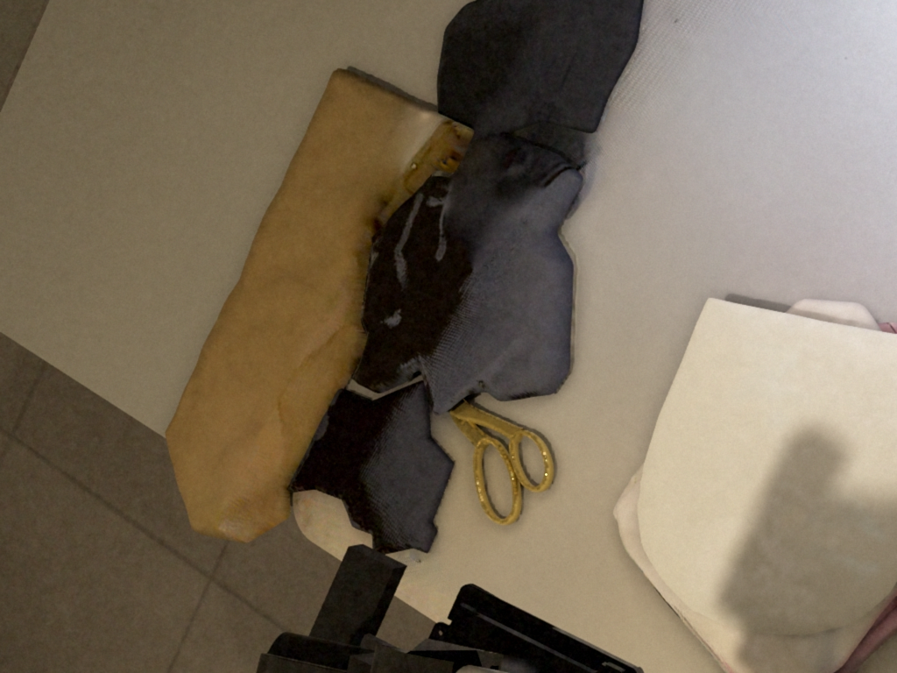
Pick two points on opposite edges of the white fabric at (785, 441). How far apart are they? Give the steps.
Physical size ~ 18.9 cm
Opposite edges: (749, 630), (810, 318)
Size in the image = sqrt((810 - 749)**2 + (630 - 318)**2) = 318 px
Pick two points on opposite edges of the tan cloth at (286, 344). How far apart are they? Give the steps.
Physical size ~ 35.1 cm
Opposite edges: (197, 532), (406, 97)
Size in the image = sqrt((406 - 197)**2 + (532 - 97)**2) = 483 px
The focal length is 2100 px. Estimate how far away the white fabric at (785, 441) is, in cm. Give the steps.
Distance from the camera = focal length * physical size / size in the image = 2100 * 18.9 / 318 = 124.8 cm
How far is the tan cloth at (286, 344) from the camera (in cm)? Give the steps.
Distance from the camera = focal length * physical size / size in the image = 2100 * 35.1 / 483 = 152.6 cm
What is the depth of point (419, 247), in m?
1.462
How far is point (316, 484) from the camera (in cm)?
148.7
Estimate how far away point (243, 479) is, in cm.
151.3
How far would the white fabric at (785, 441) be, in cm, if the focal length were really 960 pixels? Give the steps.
Distance from the camera = focal length * physical size / size in the image = 960 * 18.9 / 318 = 57.1 cm
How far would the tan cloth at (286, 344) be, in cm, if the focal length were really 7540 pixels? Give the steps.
Distance from the camera = focal length * physical size / size in the image = 7540 * 35.1 / 483 = 547.9 cm
